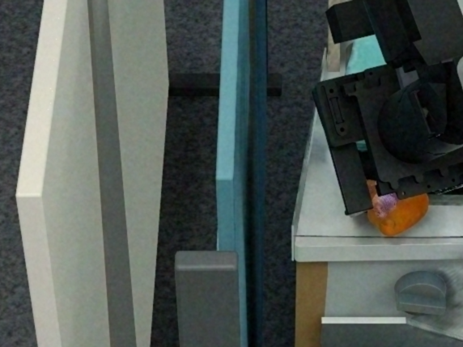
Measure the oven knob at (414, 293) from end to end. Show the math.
Physical size ≈ 4.1 cm
Edges: (395, 293), (445, 293)
Size in pixels = 445 - 395 = 50 px
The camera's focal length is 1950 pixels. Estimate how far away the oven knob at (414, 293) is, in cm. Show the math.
Distance = focal length · physical size / size in pixels = 1950 · 4.1 / 50 = 159.9 cm
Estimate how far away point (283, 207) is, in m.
2.454
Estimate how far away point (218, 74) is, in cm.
260.4
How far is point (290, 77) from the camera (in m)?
2.625
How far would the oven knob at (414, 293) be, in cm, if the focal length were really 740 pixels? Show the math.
Distance = focal length · physical size / size in pixels = 740 · 4.1 / 50 = 60.7 cm
